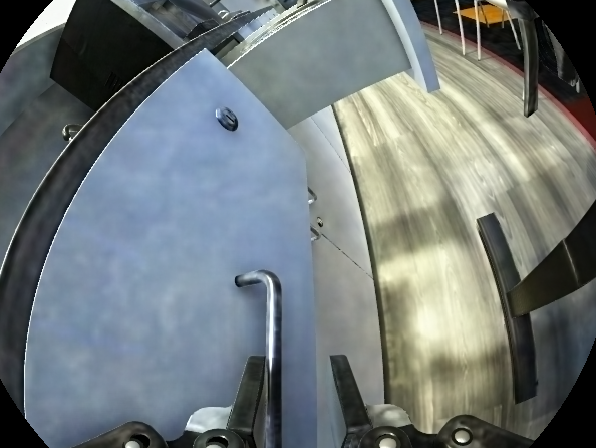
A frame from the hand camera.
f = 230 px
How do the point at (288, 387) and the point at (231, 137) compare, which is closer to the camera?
That's the point at (288, 387).
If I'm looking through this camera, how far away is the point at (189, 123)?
12 cm, roughly.
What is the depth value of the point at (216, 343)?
The depth is 9 cm.
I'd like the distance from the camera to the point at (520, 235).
It's about 52 cm away.
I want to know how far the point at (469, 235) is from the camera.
Approximately 65 cm.
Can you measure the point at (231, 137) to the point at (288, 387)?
That's roughly 17 cm.
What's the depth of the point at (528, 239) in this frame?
It's roughly 49 cm from the lens.
